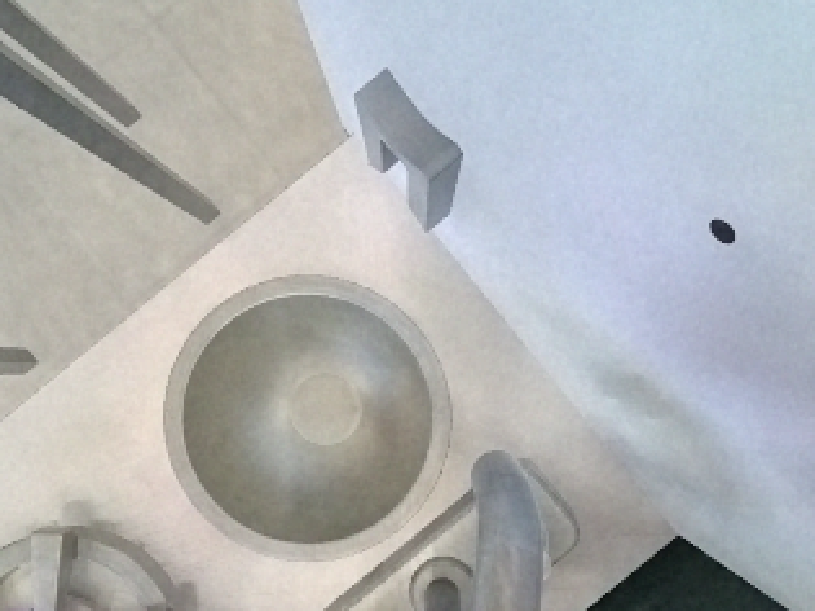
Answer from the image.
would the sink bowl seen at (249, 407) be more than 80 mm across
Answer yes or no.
Yes
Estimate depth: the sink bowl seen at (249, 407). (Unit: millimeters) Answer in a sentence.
The scene depth at the sink bowl seen at (249, 407) is 331 mm.
